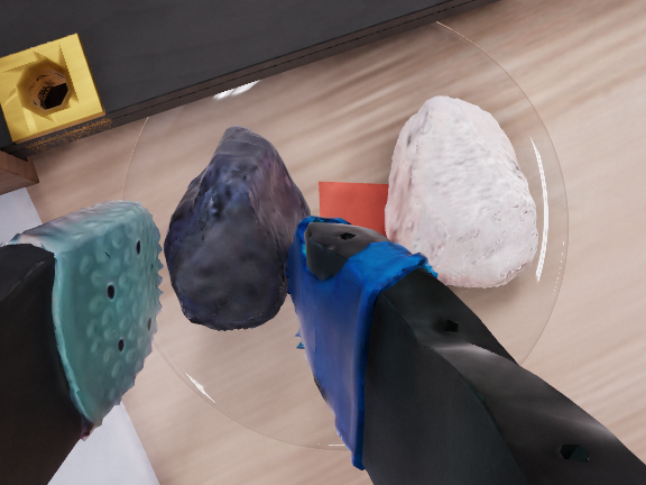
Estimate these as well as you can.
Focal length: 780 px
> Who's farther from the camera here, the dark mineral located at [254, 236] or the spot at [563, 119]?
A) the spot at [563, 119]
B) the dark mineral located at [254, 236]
A
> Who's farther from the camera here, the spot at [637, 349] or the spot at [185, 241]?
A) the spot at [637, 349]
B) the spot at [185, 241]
A
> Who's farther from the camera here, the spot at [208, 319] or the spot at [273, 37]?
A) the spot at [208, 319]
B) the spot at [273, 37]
B
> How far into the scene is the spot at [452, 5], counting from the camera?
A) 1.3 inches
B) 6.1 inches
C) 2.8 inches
B
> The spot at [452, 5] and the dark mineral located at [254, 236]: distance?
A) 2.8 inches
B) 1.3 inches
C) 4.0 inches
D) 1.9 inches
A
